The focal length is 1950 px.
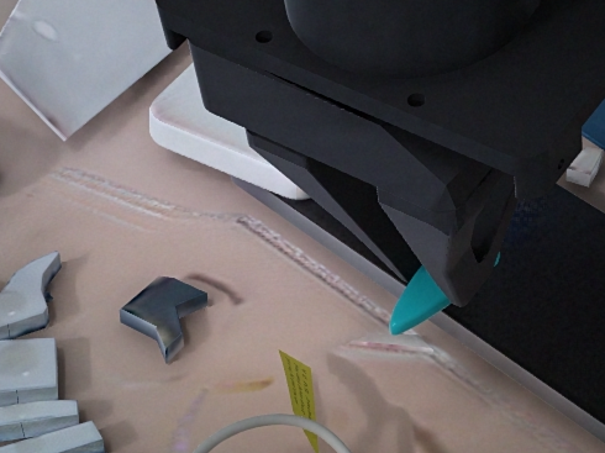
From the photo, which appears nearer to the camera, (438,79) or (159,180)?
(438,79)

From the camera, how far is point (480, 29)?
40.5cm

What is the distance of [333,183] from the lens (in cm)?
45.3

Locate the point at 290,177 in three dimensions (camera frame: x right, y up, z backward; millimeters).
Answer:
(-3, 12, -459)

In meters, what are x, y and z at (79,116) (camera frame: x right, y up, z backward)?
(-0.072, 0.035, -0.627)

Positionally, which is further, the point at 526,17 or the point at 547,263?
the point at 547,263

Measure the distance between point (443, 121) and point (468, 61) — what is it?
0.055 feet

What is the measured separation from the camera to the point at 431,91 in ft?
1.34

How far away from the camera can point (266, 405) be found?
54.1cm

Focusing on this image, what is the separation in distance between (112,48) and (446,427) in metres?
0.19

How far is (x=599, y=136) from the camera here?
63.1 cm

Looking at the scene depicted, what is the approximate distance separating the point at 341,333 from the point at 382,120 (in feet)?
0.49

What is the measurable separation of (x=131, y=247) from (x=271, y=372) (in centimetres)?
7.0

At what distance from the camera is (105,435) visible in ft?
1.75

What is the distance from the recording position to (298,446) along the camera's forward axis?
52.9cm

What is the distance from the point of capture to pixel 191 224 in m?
0.60

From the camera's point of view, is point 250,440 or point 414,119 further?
point 250,440
